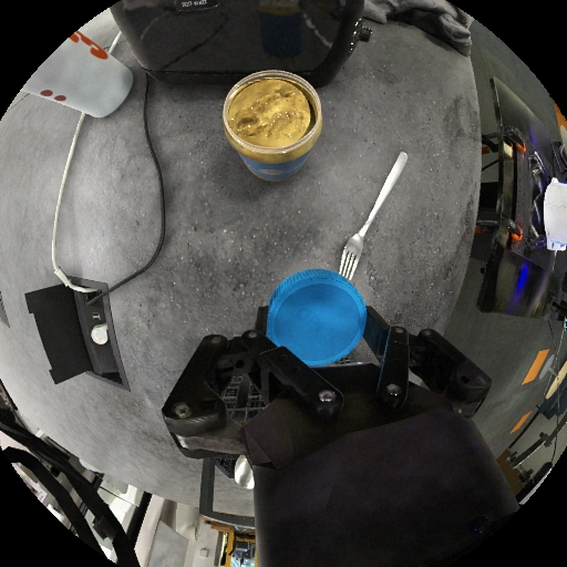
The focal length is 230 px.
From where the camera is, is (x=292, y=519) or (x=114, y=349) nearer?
(x=292, y=519)

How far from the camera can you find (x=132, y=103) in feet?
0.646

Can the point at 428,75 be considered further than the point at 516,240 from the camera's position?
No

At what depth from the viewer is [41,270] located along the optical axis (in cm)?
26.5

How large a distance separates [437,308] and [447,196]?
0.560 feet

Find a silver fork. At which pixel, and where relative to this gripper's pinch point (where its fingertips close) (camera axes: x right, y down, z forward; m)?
[402, 158], offset (0.129, -0.183, 0.060)

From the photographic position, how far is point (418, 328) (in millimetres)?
304

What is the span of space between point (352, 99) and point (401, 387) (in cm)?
30.9

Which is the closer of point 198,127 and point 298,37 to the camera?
point 298,37

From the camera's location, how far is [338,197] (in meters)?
0.249

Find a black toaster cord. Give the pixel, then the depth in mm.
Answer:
[92, 295], 287 mm

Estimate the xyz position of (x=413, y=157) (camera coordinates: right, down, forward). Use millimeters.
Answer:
(172, -166, 231)

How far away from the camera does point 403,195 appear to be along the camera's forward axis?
0.809 ft

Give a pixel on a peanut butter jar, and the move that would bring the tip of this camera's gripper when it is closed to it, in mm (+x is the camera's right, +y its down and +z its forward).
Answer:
(281, 129), offset (-25, -135, -34)

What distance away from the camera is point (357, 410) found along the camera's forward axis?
0.068 m

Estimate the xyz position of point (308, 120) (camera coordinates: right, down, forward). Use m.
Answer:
(0.018, -0.116, 0.130)

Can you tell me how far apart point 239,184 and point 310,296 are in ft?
0.564

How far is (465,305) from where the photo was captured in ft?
4.448

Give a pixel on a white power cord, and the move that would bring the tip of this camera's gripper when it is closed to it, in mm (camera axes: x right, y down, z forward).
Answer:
[60, 275], offset (-391, -37, 71)

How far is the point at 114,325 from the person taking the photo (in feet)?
0.974

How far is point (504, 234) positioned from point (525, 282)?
0.191m
